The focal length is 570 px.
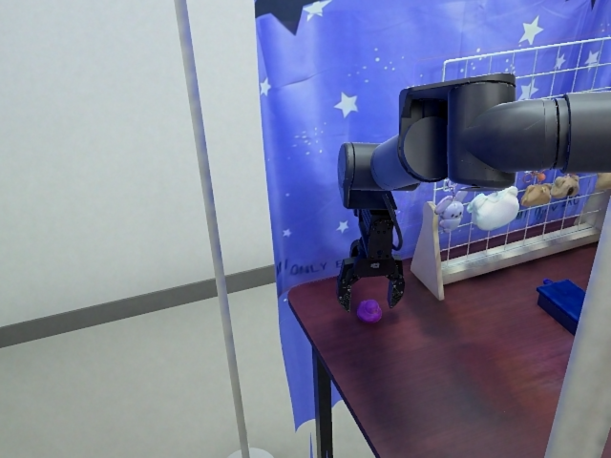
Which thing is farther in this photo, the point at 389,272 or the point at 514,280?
the point at 514,280

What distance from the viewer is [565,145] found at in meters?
0.577

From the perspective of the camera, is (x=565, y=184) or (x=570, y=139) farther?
(x=565, y=184)

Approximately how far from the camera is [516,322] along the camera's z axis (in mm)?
1110

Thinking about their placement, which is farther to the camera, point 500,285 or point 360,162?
point 500,285

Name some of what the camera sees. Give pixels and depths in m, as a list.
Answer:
- white plush keychain (485,208): 1.131 m
- beige plush keychain (566,182): 1.188 m
- lavender plush keychain (447,211): 1.114 m
- white wire grid display rack (459,267): 1.226 m
- purple rubber duck (369,316): 1.115 m

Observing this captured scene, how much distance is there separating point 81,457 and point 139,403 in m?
0.250

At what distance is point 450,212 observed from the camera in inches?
43.88

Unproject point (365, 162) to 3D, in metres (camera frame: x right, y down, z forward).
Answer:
(0.091, -0.101, 0.871)

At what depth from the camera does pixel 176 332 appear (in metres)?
2.266

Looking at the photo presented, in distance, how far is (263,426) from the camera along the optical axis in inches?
72.64

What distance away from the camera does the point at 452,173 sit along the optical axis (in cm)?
65.7

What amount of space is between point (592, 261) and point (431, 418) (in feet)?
2.011

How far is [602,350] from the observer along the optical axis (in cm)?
22.0

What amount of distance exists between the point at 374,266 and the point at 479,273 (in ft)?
1.096

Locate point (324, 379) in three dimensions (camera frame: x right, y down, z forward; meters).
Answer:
(0.043, 0.343, 1.302)

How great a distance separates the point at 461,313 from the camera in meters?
1.140

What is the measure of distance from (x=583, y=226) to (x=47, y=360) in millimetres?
1894
